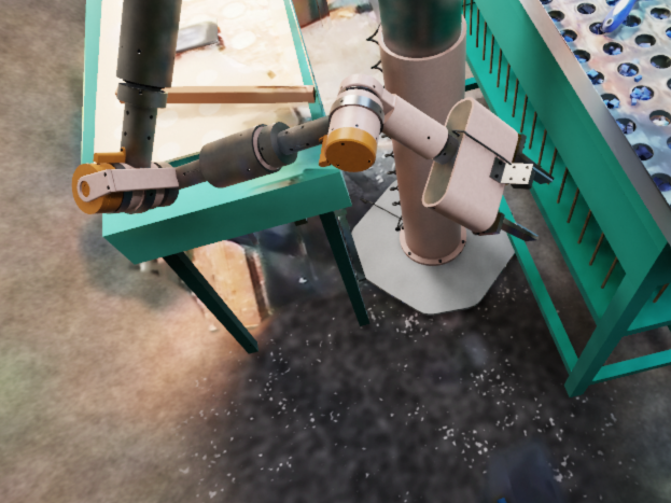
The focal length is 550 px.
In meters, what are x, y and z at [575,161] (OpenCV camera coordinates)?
(0.453, -0.171, 1.040)

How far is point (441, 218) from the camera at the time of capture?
1.531m

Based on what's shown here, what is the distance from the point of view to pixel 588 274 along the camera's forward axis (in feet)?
3.906

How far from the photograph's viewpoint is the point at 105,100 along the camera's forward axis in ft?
3.528

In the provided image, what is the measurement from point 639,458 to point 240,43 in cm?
135.3

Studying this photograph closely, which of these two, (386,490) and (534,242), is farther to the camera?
(534,242)

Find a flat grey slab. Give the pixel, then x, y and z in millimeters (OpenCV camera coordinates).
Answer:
[187,42], at (-295, -418, 1107)

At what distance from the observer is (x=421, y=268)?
1.727 metres

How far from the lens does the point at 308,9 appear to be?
2367mm

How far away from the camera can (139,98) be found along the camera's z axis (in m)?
0.673

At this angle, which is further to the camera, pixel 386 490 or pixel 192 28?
pixel 386 490

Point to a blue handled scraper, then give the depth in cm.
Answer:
(624, 11), 97.4 cm

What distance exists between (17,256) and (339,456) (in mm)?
1444

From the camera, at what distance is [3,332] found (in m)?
1.927

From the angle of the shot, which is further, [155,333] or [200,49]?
[155,333]

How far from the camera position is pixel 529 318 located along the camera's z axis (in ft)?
5.285

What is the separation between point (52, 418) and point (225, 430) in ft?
1.885

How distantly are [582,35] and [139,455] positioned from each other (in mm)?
1543

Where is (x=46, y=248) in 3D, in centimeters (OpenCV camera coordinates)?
(-108.5, -1.2, 208.7)
